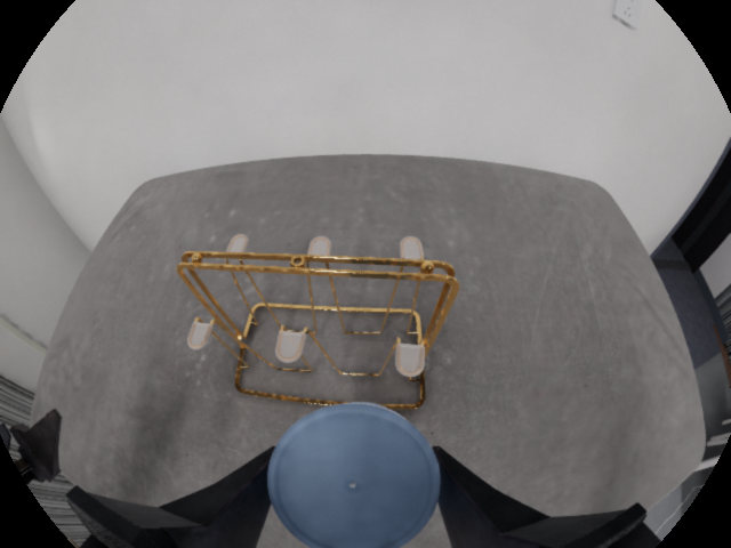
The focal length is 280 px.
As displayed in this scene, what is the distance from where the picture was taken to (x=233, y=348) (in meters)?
0.330

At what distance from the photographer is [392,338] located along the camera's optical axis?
339 mm

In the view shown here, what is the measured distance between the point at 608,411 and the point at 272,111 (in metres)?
0.827

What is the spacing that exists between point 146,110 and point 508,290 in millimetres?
880

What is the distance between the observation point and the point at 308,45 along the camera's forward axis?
1.289 ft

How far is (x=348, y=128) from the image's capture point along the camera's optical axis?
1.818 ft

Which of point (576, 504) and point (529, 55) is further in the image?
point (529, 55)

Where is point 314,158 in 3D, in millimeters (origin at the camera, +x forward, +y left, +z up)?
(590, 117, 268)

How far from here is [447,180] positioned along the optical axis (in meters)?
0.530

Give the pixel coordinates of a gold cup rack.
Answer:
(415, 367)

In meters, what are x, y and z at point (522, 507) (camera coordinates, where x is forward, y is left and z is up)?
(0.049, -0.045, -0.067)

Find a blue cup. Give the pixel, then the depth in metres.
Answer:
[368, 494], 0.067 metres

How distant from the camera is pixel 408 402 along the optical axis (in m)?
0.291

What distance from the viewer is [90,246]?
2.763 feet

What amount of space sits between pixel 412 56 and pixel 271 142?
37.1cm

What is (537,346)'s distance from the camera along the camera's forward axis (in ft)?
1.053

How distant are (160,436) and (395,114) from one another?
71.1 cm

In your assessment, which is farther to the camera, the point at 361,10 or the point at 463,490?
the point at 361,10

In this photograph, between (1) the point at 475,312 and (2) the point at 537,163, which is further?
(2) the point at 537,163
